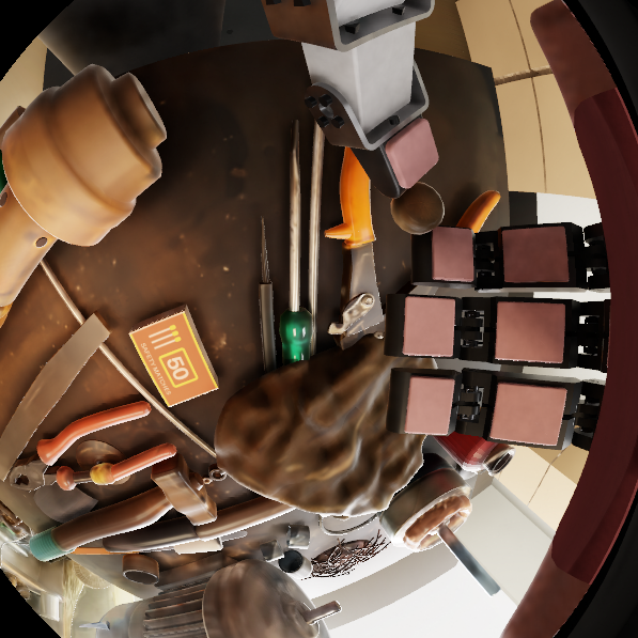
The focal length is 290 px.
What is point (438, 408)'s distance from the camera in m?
0.105

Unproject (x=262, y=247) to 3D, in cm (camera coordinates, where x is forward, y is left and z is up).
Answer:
(17.6, 3.5, 4.4)

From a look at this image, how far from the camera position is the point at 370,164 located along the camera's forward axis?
0.096 m

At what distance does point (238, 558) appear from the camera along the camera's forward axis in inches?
11.13

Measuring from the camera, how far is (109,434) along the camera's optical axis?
0.599ft

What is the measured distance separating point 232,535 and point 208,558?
0.201 feet

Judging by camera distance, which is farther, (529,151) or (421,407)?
(529,151)

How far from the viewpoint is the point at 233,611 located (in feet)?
0.548

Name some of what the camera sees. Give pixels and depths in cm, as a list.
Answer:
- electric motor [249,606]: 18.0 cm
- green handled screwdriver [298,325]: 18.5 cm
- hammer [195,504]: 19.8 cm
- orange matchbox [165,354]: 16.7 cm

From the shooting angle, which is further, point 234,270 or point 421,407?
point 234,270

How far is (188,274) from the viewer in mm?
172

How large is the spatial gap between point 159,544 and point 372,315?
0.298 meters

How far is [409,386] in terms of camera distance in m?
0.108

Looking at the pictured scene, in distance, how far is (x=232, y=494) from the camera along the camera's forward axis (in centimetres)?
24.1

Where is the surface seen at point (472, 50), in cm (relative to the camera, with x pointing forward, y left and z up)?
(80.7, -65.3, 124.7)

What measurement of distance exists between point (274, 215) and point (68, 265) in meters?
0.142

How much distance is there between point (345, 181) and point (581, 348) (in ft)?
6.005
